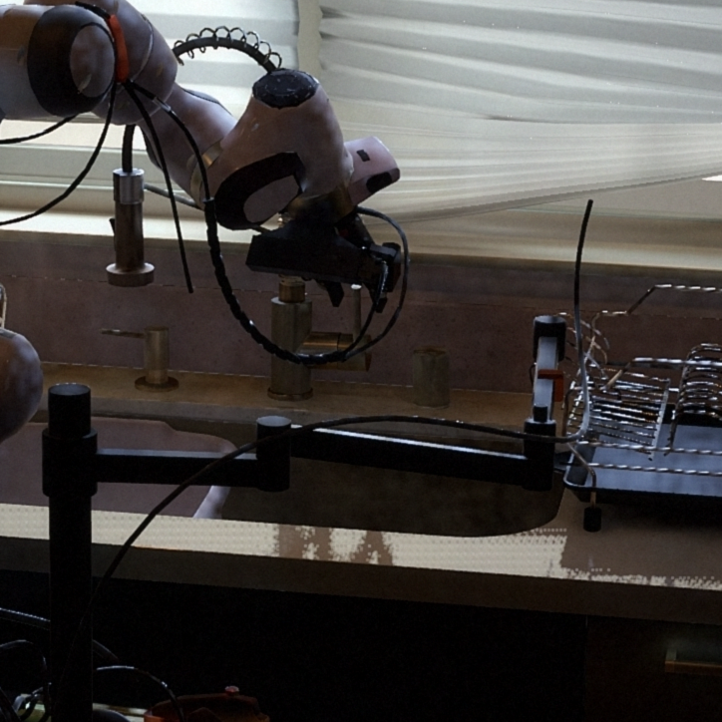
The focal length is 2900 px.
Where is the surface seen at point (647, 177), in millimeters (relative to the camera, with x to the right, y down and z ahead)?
(335, -215, 3386)

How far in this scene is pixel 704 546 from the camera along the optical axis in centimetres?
290.6

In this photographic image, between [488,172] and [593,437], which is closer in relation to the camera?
[593,437]

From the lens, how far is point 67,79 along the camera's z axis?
2703 millimetres

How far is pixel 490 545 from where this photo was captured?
2897 mm

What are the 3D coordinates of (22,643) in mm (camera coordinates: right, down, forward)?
(-299, 250, 2559)

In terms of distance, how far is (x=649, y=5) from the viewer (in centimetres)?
334.4

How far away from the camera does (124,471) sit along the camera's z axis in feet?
7.509

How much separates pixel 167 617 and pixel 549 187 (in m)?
0.798

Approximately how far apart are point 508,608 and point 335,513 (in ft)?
1.811

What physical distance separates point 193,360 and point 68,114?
780 mm

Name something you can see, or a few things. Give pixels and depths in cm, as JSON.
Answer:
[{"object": "metal air gap cap", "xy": [431, 367], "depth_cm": 334.1}, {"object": "faucet", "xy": [134, 186], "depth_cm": 318.9}, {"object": "soap dispenser", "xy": [155, 355], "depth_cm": 339.8}]

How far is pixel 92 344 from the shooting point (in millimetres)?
3498

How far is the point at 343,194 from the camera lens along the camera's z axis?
3.153 m

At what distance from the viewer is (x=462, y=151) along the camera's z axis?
3.425m

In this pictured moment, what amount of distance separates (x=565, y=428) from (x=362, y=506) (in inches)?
19.25

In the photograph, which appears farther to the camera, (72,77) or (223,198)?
(223,198)

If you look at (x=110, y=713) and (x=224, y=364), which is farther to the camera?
(x=224, y=364)
